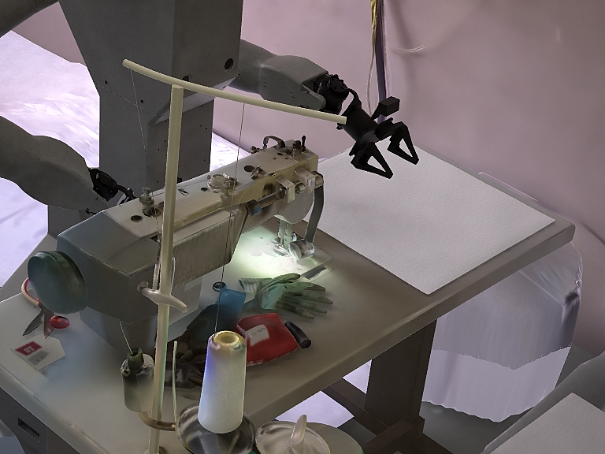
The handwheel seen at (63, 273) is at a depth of 2.1 m.
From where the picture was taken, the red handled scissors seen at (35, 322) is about 2.3 m away.
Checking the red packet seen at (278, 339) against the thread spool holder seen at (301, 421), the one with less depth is the thread spool holder.
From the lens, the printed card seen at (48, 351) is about 2.3 m away.
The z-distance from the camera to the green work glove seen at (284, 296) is 2.4 m.
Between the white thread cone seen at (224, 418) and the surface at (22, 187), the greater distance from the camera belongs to the surface at (22, 187).
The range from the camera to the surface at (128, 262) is 2.1 m.
